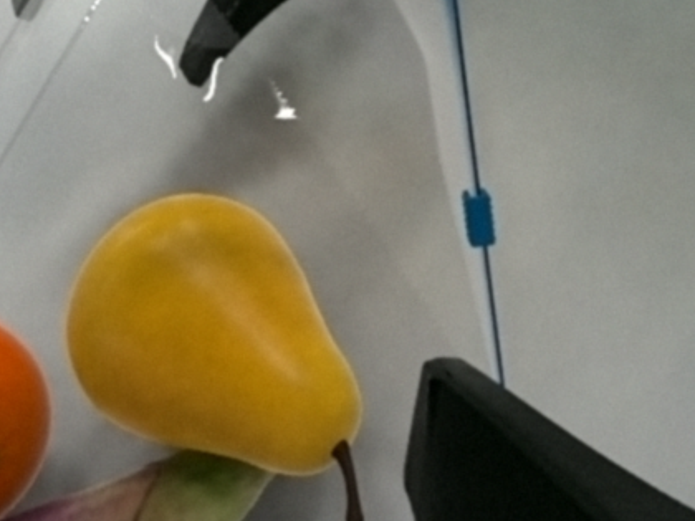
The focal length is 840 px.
Check which of point (258, 315) and point (627, 511) is farther from the camera. Answer in a sentence. -> Given point (258, 315) and point (627, 511), the farther one from the lens is point (258, 315).
How far off is point (166, 399) from whoever took this picture? A rough figure will do. Answer in a sentence. -> The camera's distance to point (166, 399) comes out to 8 in.
distance from camera to the yellow pear at (158, 320)? A rough figure will do. Answer in a sentence. -> Relative to the camera, the yellow pear at (158, 320) sits at a depth of 8 in.
Does the camera see point (469, 470) at a greater distance than point (679, 113)? Answer yes or no. -> no
which is nearer, point (669, 328) or point (507, 113)
Answer in a sentence. -> Point (669, 328) and point (507, 113) differ in depth, and the closer of them is point (669, 328).
Distance between the yellow pear at (158, 320) and point (679, 113) please
A rough figure will do. Answer in a sentence. -> Going straight from the yellow pear at (158, 320) to point (679, 113) covers 6 in.
From point (627, 511), how far is point (166, 399)? A rough figure will do. Answer in a sentence. -> In the real scene, point (627, 511) and point (166, 399) are separated by 6 in, point to point.
